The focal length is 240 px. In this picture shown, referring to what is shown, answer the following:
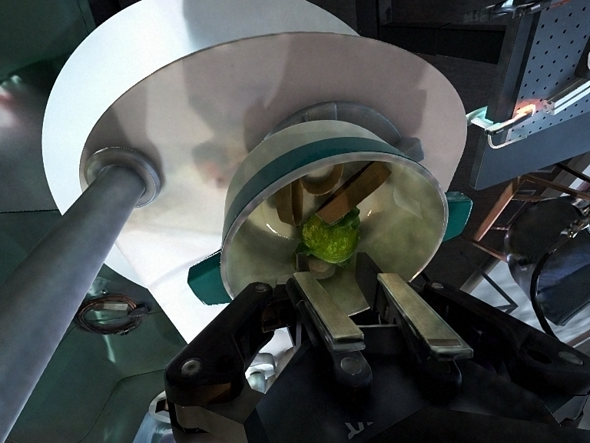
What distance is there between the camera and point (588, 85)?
1.689ft

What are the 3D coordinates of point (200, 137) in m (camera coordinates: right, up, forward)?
(-0.062, 0.055, 0.160)

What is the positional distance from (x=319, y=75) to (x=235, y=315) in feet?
0.476

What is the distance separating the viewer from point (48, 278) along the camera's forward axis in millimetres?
89

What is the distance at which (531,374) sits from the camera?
0.252ft

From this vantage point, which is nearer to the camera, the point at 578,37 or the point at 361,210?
the point at 361,210

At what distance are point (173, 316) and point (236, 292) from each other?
182 mm

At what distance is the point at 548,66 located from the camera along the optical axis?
496 mm

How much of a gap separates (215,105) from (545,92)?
738 millimetres

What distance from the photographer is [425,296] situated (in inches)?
4.78

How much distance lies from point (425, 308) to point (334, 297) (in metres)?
0.101

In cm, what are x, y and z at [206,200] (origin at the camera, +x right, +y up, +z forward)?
(-6.9, 1.6, 19.0)

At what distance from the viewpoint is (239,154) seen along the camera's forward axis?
0.173m

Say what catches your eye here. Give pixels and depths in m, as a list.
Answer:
- brown band (336, 208): 0.157 m

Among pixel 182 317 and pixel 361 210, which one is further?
pixel 182 317

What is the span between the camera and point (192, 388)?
6.9 centimetres

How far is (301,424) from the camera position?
60 mm

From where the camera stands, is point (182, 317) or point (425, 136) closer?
point (425, 136)
